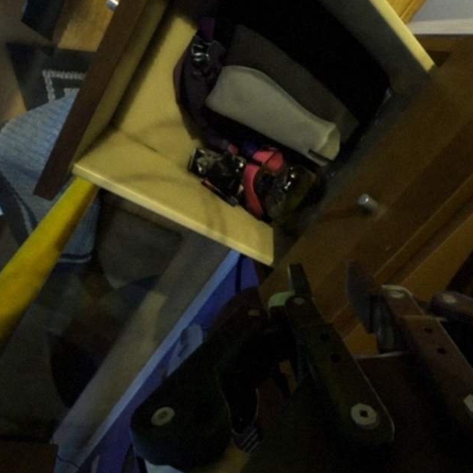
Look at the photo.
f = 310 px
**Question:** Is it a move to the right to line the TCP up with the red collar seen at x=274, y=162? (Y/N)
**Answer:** N

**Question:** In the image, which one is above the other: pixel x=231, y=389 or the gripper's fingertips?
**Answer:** The gripper's fingertips appear above pixel x=231, y=389 in the image.

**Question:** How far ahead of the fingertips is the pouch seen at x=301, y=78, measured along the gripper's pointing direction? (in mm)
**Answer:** I'd say 273 millimetres.

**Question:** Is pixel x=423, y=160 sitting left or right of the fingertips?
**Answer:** Right.

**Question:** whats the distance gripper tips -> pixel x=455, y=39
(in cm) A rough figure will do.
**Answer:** 32 centimetres, roughly.

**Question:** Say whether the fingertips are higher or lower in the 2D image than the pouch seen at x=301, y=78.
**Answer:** In the 2D image, the fingertips appear lower than the pouch seen at x=301, y=78.

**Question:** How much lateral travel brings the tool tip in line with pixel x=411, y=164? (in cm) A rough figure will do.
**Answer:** 10 centimetres to the right.

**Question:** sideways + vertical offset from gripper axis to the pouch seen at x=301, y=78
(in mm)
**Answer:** Move 21 millimetres to the right and 145 millimetres up.

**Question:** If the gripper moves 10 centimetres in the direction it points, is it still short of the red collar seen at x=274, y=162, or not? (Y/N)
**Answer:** Y

